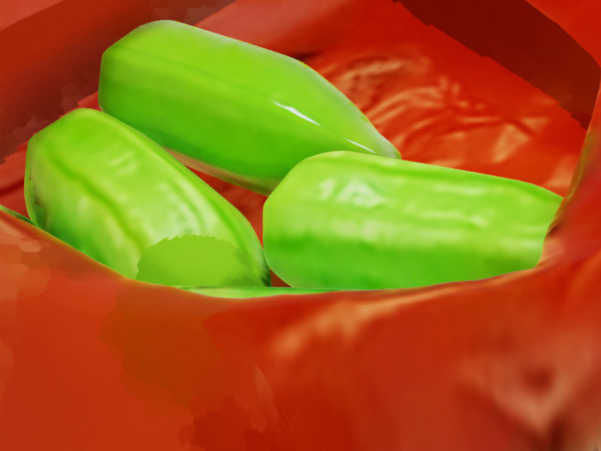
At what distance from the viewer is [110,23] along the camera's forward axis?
0.46m

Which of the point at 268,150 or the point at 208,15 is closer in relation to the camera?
the point at 268,150

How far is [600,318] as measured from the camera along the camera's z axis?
9.67 inches

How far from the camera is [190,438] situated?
0.827ft

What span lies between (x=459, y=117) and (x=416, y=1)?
0.238 feet

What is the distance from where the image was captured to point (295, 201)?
32.7 centimetres

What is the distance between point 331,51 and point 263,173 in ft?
0.33

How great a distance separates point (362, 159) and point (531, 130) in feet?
0.27

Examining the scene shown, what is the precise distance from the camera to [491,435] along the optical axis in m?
0.25

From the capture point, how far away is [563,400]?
24.9 cm

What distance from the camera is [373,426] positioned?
0.811 feet

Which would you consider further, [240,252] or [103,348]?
[240,252]

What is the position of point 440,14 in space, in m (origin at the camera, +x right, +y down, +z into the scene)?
(0.054, -0.081, 0.451)

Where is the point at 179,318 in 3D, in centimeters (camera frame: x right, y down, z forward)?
(-2.5, 1.9, 24.9)

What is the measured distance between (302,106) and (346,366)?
140mm

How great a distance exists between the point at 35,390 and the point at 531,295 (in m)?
0.11

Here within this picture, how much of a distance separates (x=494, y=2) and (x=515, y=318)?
0.725ft

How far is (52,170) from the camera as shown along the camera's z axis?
368 mm

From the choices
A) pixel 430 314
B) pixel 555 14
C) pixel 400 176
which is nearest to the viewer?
pixel 430 314

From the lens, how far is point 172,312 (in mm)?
250

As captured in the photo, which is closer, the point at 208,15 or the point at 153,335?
the point at 153,335

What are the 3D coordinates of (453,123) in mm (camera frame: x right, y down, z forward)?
(52, -35, 403)

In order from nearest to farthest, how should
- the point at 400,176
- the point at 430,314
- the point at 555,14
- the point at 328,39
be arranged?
the point at 430,314 < the point at 400,176 < the point at 555,14 < the point at 328,39
